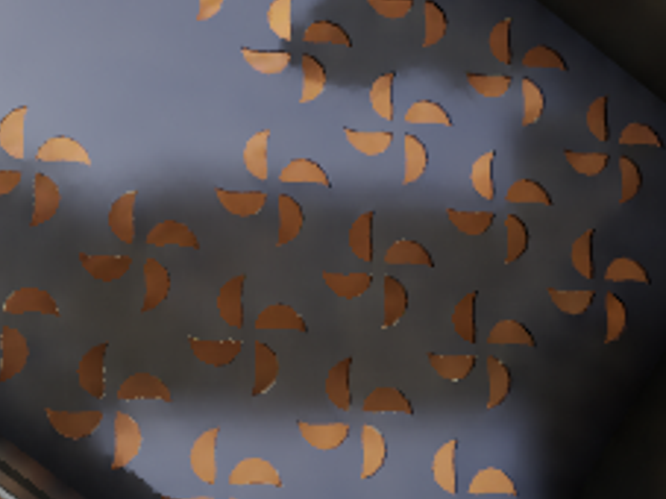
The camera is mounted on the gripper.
Tell me if the spot at pixel (591,444) is beyond 60cm from the camera. (yes/no)
Answer: no
Estimate the camera's range to the spot at pixel (321,4). [centimeters] Digits only.
Answer: 24.9
Judge whether the spot at pixel (438,165) lies more than 10cm away from the camera. (yes/no)
Answer: yes
Depth estimate for the spot at pixel (629,95), please. [centimeters] Digits only.
Answer: 27.5
Quick one: depth of the spot at pixel (121,42)? [centimeters] Digits only.
Answer: 23.0
How far is the spot at pixel (280,385) from where the picture was taken? [centimeters] Digits only.
Answer: 23.1
